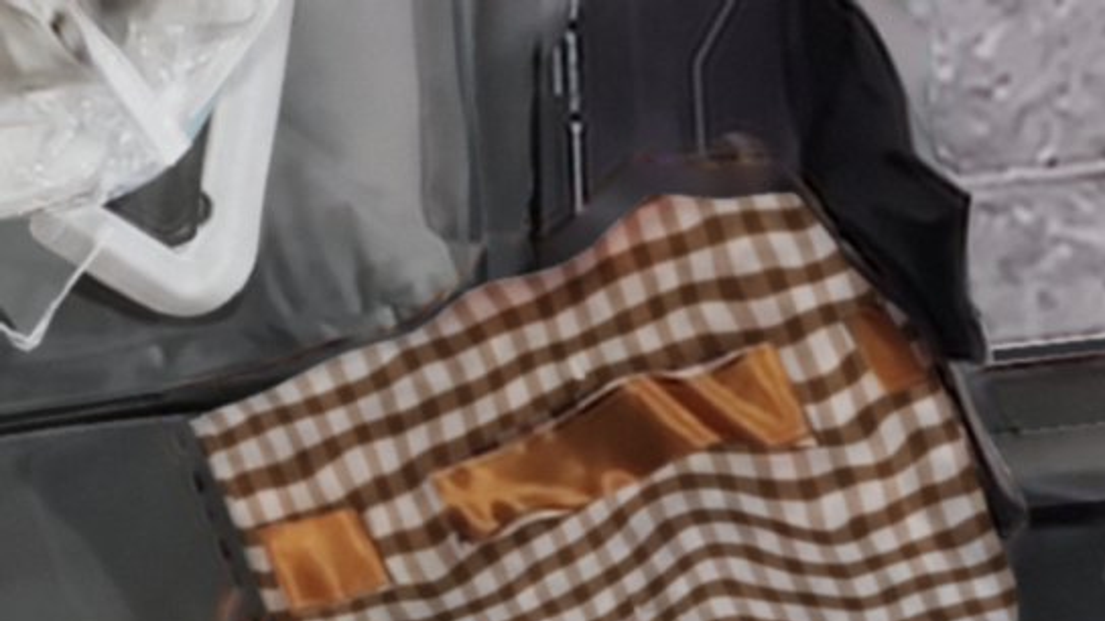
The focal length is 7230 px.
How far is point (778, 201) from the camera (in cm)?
379.0
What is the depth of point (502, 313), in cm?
373.9
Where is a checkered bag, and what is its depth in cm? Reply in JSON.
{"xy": [614, 518], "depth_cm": 369.6}
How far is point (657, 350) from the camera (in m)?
3.74
